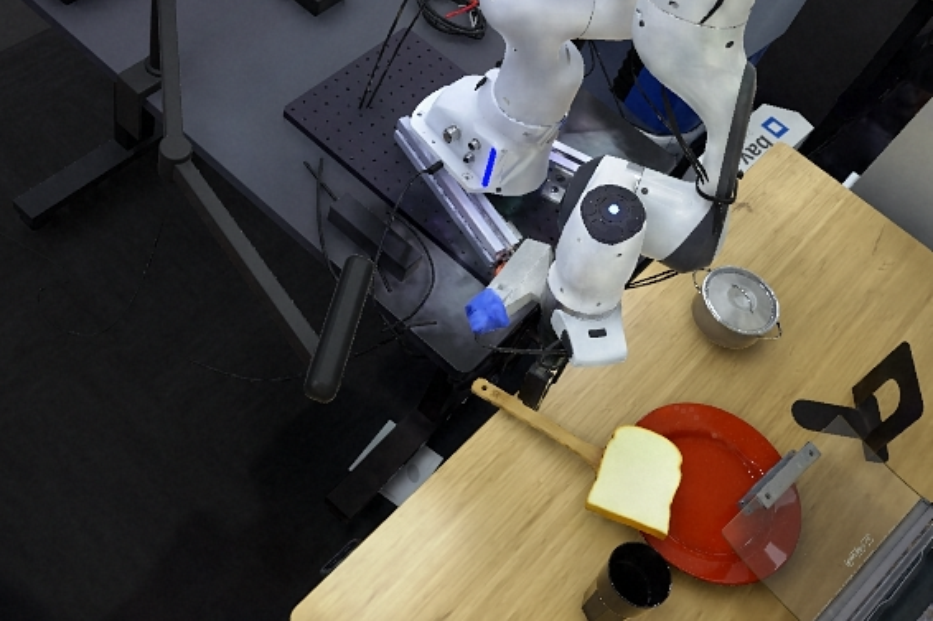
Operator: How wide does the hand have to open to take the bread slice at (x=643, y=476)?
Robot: 0.10 m
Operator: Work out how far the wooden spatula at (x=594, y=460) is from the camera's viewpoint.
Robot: 1.42 m
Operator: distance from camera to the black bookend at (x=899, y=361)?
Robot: 1.50 m
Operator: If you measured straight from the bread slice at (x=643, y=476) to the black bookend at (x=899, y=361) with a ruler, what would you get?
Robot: 0.42 m
